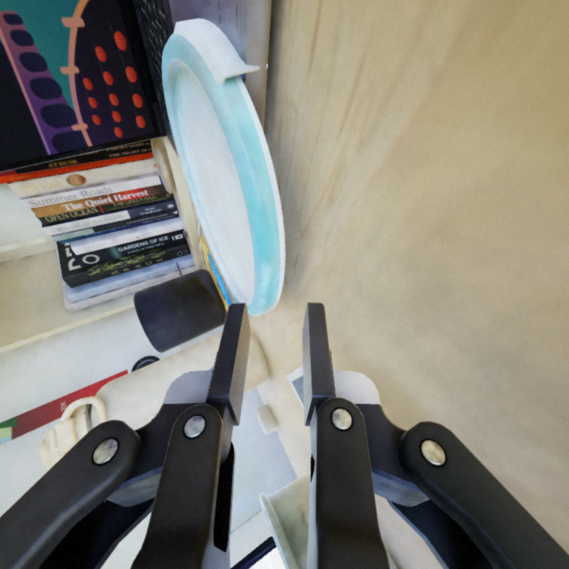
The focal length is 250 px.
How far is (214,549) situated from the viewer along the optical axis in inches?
2.03

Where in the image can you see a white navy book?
[98, 221]

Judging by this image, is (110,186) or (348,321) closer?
(348,321)

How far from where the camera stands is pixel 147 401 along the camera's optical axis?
0.291m

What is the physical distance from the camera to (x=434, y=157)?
62 millimetres

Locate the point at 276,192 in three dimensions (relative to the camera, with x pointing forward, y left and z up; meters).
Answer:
(0.107, 0.003, 0.040)

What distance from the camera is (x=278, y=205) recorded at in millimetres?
110

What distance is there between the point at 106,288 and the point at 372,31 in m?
0.643

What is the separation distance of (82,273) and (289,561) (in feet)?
1.877

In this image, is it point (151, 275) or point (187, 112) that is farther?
point (151, 275)

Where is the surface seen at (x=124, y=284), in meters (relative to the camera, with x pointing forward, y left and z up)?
(0.571, 0.356, 0.001)

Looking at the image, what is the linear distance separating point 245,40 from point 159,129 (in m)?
0.292

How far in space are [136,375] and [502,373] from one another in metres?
0.351

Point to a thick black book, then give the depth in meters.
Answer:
(80, 273), 0.515 meters

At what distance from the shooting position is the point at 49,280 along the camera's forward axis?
1.933 feet

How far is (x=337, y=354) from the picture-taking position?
149 mm

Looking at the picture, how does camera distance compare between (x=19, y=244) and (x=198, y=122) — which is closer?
(x=198, y=122)

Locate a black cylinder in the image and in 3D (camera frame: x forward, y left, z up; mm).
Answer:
(191,316), at (498, 181, -62)

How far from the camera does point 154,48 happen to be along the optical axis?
0.222 meters

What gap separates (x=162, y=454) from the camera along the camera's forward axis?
62 mm
